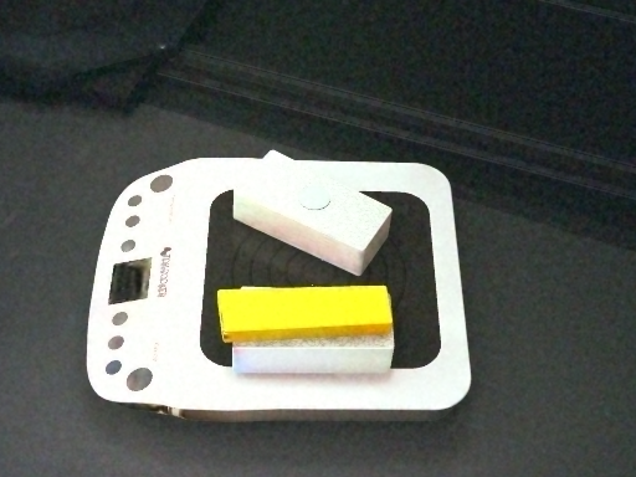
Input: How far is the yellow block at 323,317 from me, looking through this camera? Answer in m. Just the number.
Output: 0.490
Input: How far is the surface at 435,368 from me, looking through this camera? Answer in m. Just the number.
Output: 0.513
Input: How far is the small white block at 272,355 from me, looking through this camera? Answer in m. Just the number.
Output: 0.494
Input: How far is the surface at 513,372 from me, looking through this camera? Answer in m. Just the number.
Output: 0.555
